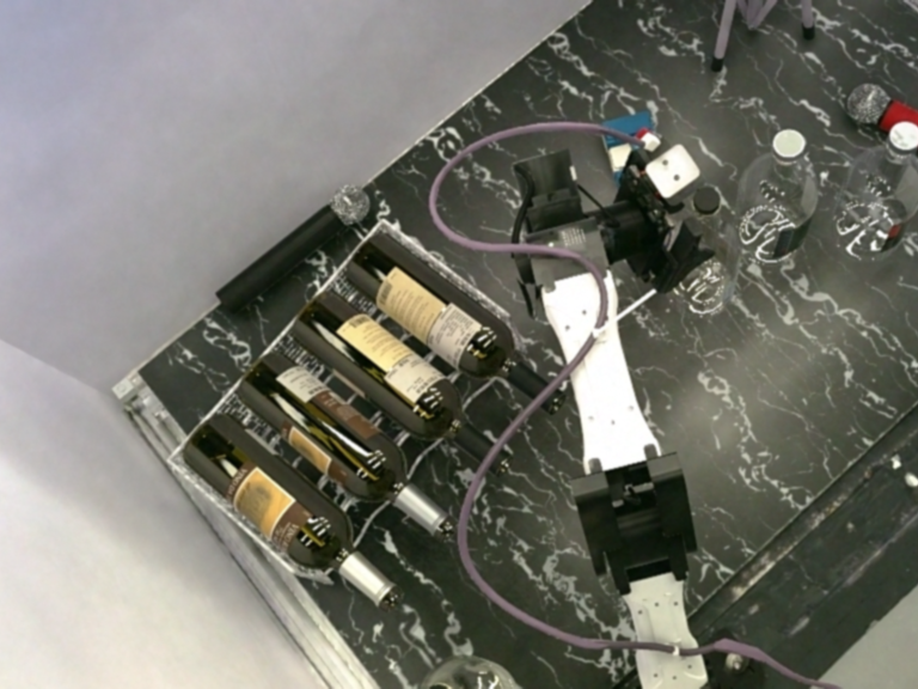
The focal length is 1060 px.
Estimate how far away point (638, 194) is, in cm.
105.0
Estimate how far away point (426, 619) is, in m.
1.26
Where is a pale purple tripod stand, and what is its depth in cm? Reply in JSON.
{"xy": [753, 18], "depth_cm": 142.5}
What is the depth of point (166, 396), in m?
1.38
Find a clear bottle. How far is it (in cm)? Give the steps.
Position in the image: (767, 237)
Edge pixels: (736, 202), (812, 214)
Apparent size = √((812 − 736)² + (214 − 202)²) = 77 px
Real size ≈ 8.8 cm
Depth = focal length × real size ÷ apparent size = 1060 × 8.8 ÷ 77 = 121.1 cm
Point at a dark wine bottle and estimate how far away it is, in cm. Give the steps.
Position in the image: (246, 469)
Edge pixels: (196, 428), (397, 605)
Apparent size = √((397 − 196)² + (605 − 428)²) = 268 px
Real size ≈ 29.6 cm
Depth = focal length × real size ÷ apparent size = 1060 × 29.6 ÷ 268 = 117.1 cm
